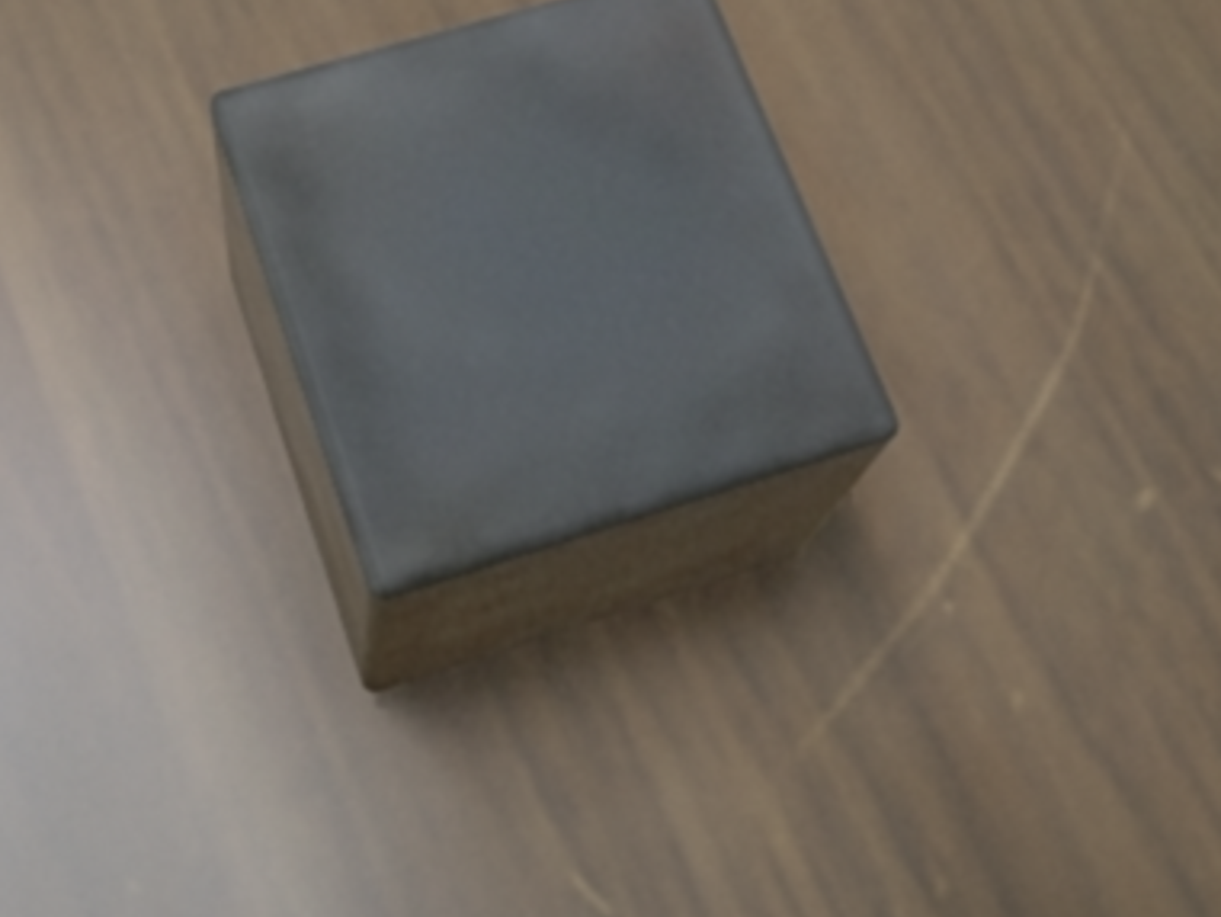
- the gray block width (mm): 61
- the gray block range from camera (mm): 199
